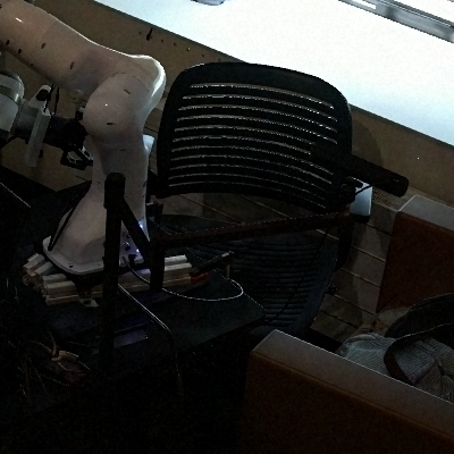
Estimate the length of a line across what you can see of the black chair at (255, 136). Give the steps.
Physical size ~ 45.9 cm
Endpoints: (159, 130), (351, 142)
Apparent size = sqrt((351 - 159)**2 + (142 - 130)**2) = 192 px
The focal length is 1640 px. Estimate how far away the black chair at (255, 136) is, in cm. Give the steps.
Depth = focal length * physical size / apparent size = 1640 * 45.9 / 192 = 392.1 cm
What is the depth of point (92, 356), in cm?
317.2
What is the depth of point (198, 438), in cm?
412.2
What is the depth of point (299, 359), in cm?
331.1
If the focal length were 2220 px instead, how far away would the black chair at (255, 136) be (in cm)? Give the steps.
Depth = focal length * physical size / apparent size = 2220 * 45.9 / 192 = 530.7 cm
